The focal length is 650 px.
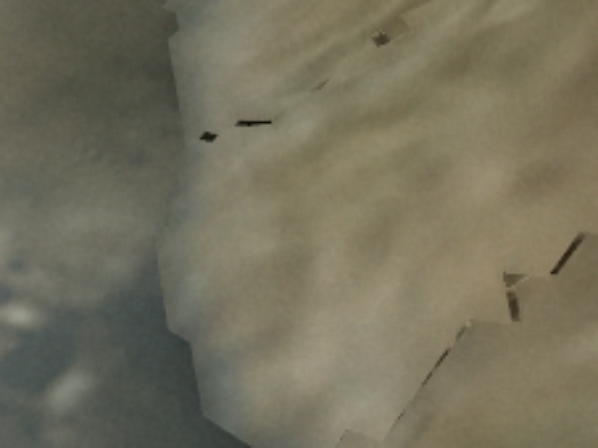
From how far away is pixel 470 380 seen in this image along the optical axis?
0.251 ft

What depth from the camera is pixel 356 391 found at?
0.263ft

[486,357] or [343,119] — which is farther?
[343,119]

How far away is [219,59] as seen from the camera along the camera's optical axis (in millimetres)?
125

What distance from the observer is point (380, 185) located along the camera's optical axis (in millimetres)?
89

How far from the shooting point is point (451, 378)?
78 millimetres

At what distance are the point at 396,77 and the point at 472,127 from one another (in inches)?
0.70

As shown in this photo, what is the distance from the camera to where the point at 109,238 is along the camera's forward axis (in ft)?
0.341

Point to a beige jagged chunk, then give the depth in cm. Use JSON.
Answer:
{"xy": [483, 140], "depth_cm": 8.4}

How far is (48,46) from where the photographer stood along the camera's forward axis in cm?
13.4

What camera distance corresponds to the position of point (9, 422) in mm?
83

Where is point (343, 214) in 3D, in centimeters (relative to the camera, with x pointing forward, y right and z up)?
(9.0, 0.6, 0.1)

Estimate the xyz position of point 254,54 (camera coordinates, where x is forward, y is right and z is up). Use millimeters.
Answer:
(123, -9, 32)

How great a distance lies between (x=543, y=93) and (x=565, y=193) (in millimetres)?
13

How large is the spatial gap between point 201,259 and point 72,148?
38mm
